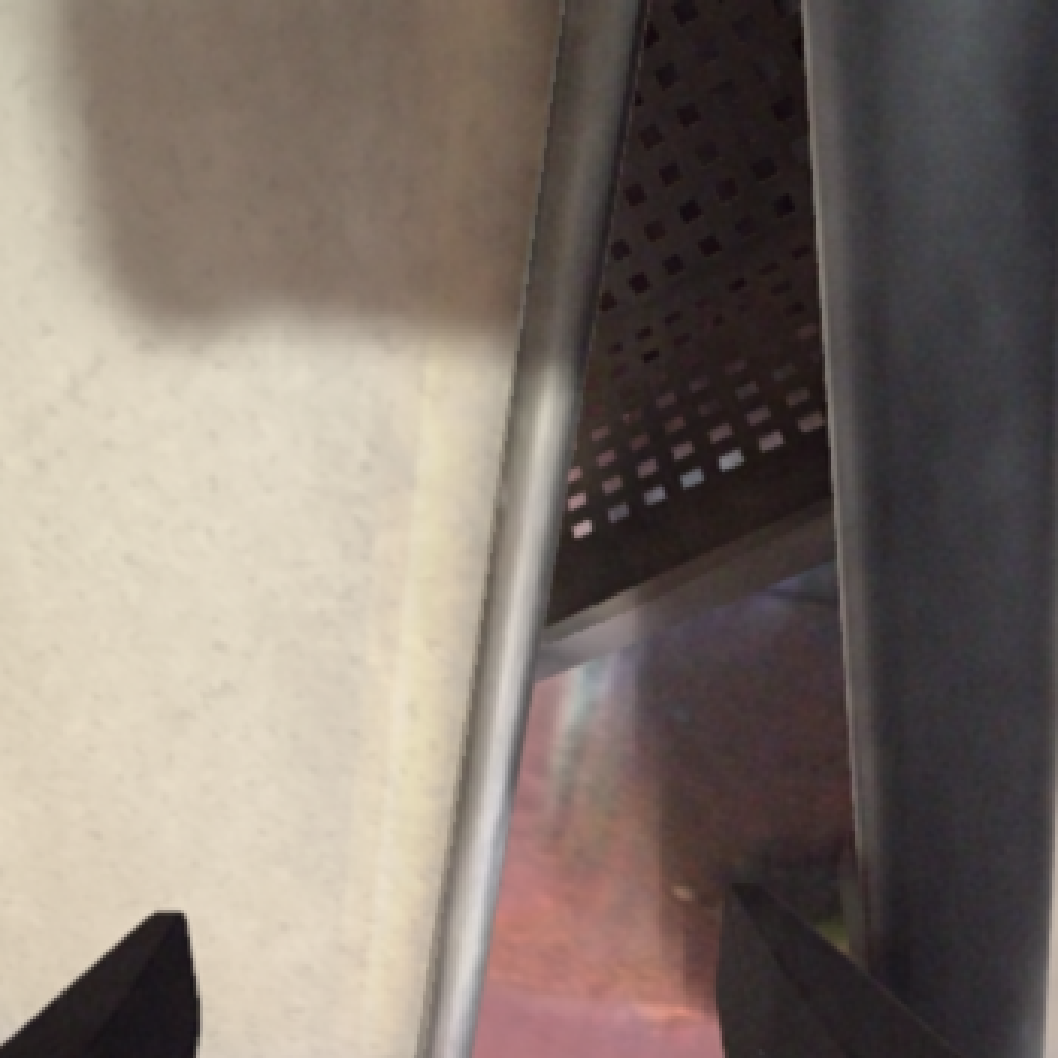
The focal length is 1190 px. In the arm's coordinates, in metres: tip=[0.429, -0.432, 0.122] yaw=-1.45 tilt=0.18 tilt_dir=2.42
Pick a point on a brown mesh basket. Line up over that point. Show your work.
Brown mesh basket: pixel (684, 542)
Where the gripper would land: (557, 356)
Gap right in the image: about 0.031 m
Gap up in the image: about -0.081 m
Image right, in the arm's axes = (cos(yaw), sin(yaw)) = (cos(-1.45), sin(-1.45)) = (0.121, -0.993)
Image up, in the arm's axes = (-sin(yaw), cos(yaw)) = (0.993, 0.121)
Move = gap right * image right + gap up * image up = 0.031 * (0.121, -0.993) + (-0.081) * (0.993, 0.121) = (-0.077, -0.041) m
Goal = tip + move = (0.429, -0.432) + (-0.077, -0.041) = (0.352, -0.473) m
Length of the move = sqrt((-0.077)^2 + (-0.041)^2) = 0.087 m
Lined up already (within 0.02 m)? 0.087 >= 0.02, so no
